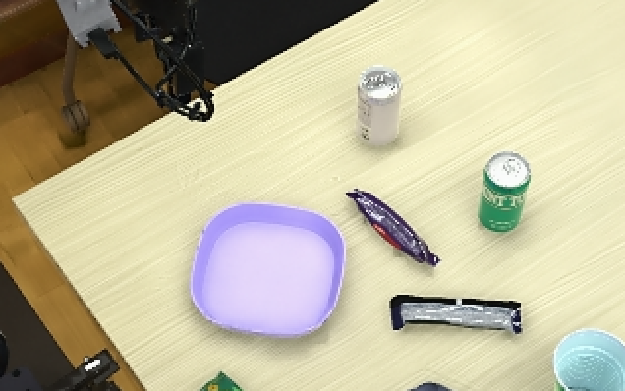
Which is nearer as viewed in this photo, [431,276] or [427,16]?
[431,276]

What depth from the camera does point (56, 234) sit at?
68.32 inches

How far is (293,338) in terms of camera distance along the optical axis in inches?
65.01

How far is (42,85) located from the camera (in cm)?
276.4

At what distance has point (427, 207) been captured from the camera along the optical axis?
1.759 m

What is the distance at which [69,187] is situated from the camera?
5.828 ft

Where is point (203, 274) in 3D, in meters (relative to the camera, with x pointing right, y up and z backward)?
(-0.134, -0.097, -1.693)

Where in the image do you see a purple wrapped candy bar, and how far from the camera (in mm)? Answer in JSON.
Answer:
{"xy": [394, 226], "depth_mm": 1711}

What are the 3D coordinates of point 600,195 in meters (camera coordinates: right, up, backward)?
(0.372, 0.000, -1.770)

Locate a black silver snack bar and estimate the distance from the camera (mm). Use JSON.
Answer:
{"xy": [423, 305], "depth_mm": 1652}

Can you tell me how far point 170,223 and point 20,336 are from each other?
0.274m

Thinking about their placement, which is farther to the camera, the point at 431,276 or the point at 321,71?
the point at 321,71

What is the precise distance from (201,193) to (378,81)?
26.9 centimetres

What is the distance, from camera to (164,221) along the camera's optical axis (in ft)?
5.732

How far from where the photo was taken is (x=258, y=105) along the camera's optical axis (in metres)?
1.853

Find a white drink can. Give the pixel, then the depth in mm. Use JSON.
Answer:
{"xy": [382, 130], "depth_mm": 1779}

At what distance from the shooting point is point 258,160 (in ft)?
5.910

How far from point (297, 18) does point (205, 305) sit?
30.84 inches

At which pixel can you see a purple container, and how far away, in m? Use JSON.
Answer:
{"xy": [256, 285], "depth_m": 1.687}

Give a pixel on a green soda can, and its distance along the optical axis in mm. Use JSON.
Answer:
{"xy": [510, 205], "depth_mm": 1679}

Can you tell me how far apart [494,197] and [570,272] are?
0.459 ft

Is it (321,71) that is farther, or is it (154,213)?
(321,71)

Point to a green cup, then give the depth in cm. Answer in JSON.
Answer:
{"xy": [592, 380], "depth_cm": 159.0}
